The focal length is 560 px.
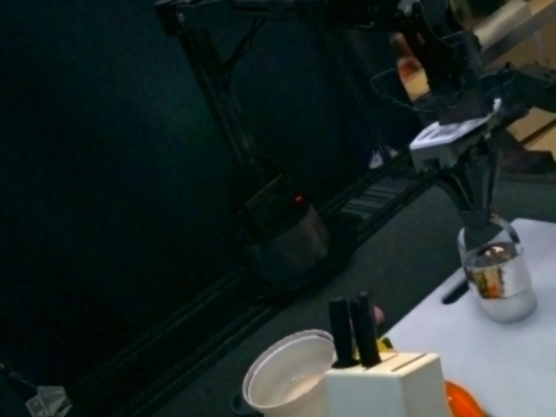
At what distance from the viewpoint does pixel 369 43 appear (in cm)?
120.7

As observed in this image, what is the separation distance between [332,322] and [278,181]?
46.4 centimetres

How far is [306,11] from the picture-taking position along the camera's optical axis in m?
0.583

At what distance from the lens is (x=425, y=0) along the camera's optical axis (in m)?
0.489

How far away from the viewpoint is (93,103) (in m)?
0.920

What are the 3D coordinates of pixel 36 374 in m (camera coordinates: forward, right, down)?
(0.910, -0.376, 0.259)

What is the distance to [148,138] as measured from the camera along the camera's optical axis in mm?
989

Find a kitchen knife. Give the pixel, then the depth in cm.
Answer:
(362, 328), 43.0 cm

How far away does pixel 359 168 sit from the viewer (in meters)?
1.133

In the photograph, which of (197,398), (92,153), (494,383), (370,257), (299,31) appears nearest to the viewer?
(494,383)

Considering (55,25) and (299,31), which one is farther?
(299,31)

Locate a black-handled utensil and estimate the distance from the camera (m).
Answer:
(345, 345), 0.439 m

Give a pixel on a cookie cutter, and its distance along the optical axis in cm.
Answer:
(488,283), 54.8 cm

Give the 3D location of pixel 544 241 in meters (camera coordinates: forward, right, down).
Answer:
(0.656, 0.322, 0.040)

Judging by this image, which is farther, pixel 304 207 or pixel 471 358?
pixel 304 207

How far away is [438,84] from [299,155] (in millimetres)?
572

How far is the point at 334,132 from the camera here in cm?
109.9

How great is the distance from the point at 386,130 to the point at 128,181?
530 mm

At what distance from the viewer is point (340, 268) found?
0.874 meters

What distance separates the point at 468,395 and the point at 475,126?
9.42 inches
